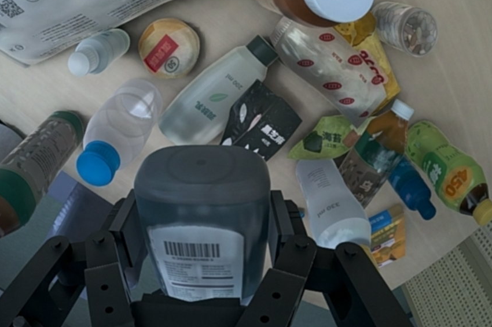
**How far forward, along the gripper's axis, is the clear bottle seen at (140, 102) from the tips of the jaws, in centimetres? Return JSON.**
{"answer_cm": 15.0}

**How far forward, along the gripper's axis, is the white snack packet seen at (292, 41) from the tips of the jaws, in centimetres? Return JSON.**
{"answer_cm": 16.7}

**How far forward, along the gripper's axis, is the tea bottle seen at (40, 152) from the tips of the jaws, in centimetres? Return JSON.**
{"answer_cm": 11.6}

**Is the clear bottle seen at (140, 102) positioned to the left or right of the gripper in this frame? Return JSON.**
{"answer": "left"}

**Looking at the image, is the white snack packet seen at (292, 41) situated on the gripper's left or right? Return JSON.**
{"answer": "right"}

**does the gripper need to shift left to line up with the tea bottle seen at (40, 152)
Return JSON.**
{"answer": true}

